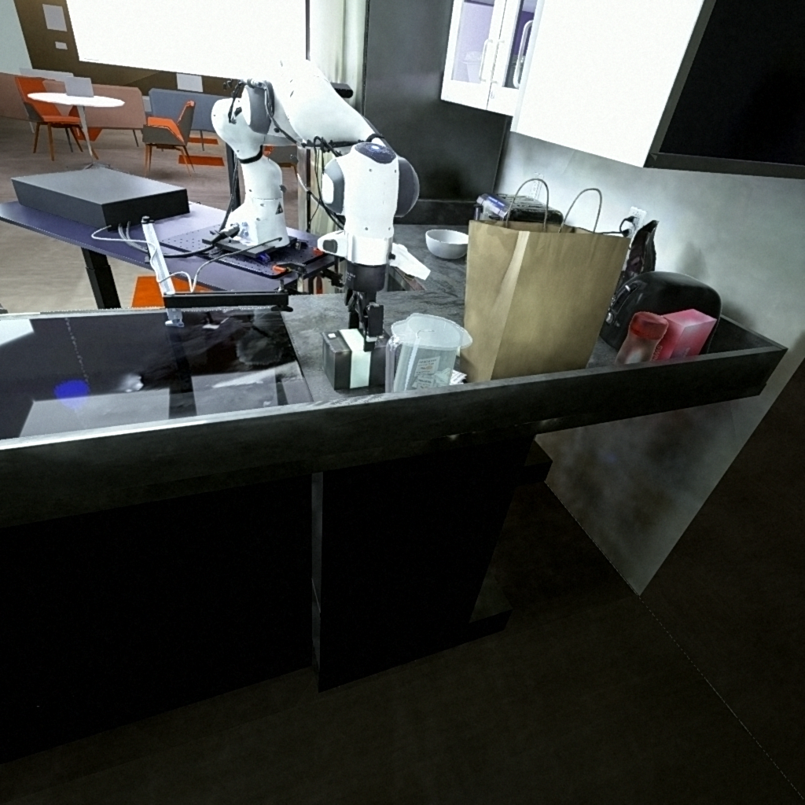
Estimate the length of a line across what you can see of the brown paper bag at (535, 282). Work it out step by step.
Actual size ≈ 29.9 cm
Opposite edges: (466, 278), (615, 288)
Apparent size = √((615 − 466)² + (288 − 278)²) = 149 px
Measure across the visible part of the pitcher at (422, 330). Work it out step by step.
Actual size ≈ 13.7 cm
Opposite edges: (391, 326), (472, 338)
Apparent size = √((472 − 391)² + (338 − 326)²) = 82 px
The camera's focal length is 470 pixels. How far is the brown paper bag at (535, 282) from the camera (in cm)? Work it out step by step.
Distance from the camera = focal length × actual size / apparent size = 470 × 29.9 / 149 = 94.3 cm
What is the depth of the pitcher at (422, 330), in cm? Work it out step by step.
Distance from the camera = focal length × actual size / apparent size = 470 × 13.7 / 82 = 78.5 cm
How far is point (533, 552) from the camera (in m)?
1.75
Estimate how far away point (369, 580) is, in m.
1.05
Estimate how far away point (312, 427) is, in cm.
73.8
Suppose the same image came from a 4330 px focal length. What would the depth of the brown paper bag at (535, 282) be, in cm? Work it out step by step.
Distance from the camera = focal length × actual size / apparent size = 4330 × 29.9 / 149 = 868.9 cm
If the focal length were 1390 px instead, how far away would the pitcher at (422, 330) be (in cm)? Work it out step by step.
Distance from the camera = focal length × actual size / apparent size = 1390 × 13.7 / 82 = 232.2 cm
